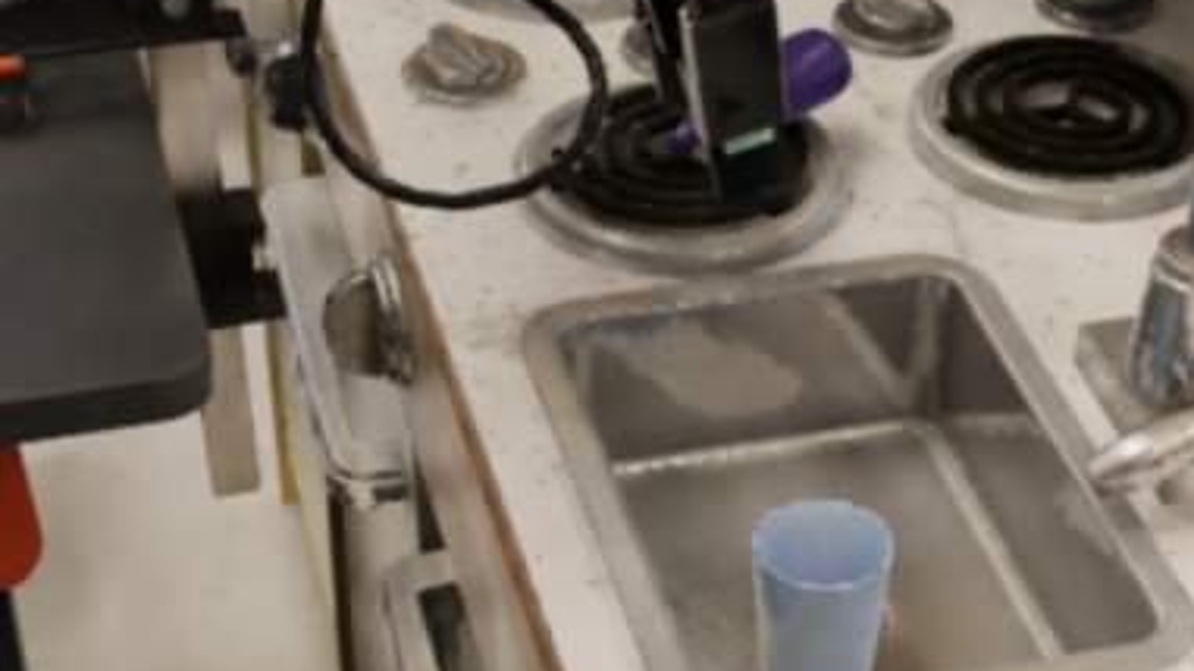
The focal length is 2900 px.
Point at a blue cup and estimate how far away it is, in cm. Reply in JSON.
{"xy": [847, 550], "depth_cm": 102.1}
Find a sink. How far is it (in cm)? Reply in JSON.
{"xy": [769, 387], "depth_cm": 112.7}
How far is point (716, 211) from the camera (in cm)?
111.7
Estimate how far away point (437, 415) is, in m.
1.106
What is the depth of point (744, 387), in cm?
112.4
